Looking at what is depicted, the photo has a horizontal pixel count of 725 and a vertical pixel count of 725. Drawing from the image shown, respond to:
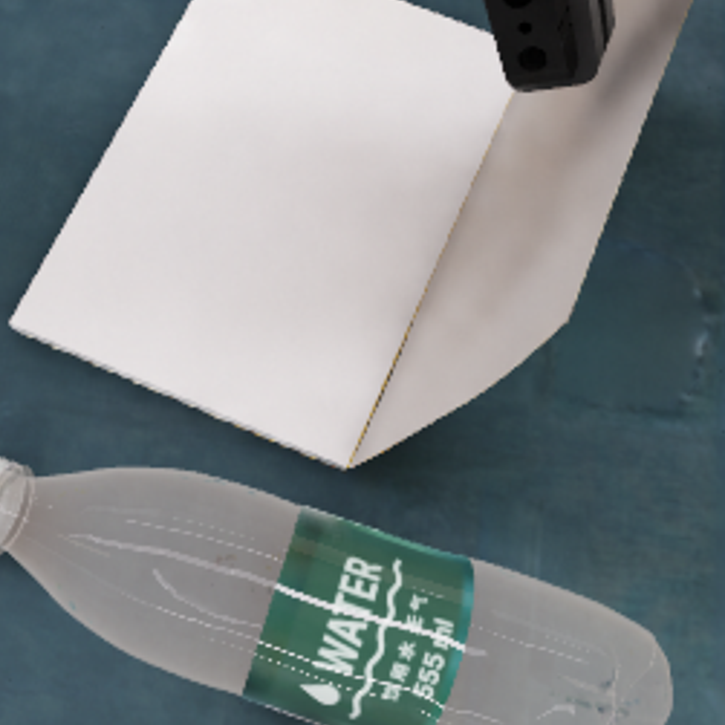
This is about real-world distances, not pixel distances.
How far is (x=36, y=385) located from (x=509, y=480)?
0.620 ft

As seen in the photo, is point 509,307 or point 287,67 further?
point 287,67

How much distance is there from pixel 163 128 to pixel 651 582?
10.50 inches

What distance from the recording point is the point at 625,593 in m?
0.269

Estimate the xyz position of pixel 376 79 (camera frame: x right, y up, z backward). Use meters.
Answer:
(0.002, 0.117, -0.335)

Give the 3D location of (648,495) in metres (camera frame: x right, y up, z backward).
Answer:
(0.107, -0.054, -0.285)

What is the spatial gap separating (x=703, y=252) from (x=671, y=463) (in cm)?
9.4

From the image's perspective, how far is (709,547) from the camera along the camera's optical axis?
0.921 ft

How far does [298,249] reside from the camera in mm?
298

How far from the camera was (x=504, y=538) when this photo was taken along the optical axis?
0.886 feet

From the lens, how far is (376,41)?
1.125 feet

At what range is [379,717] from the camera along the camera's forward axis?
189mm

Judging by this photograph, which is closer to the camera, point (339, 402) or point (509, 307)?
point (509, 307)

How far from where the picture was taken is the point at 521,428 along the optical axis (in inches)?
11.36

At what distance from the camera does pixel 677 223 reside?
335 mm

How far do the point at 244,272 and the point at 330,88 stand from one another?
0.310ft
